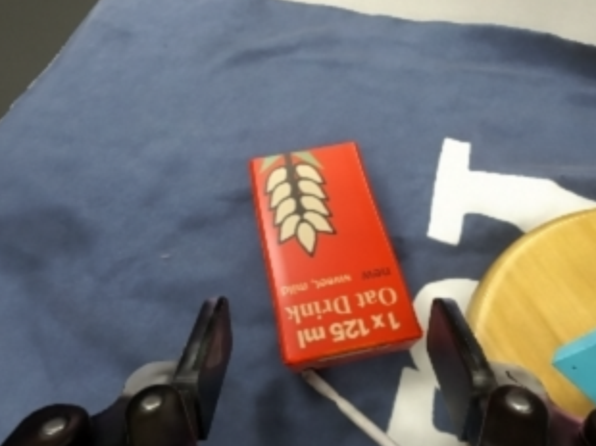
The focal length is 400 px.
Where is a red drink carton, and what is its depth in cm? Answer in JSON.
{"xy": [368, 295], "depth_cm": 14.3}
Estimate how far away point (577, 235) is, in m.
0.172
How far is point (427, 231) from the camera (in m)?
0.183
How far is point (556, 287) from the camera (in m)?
0.162
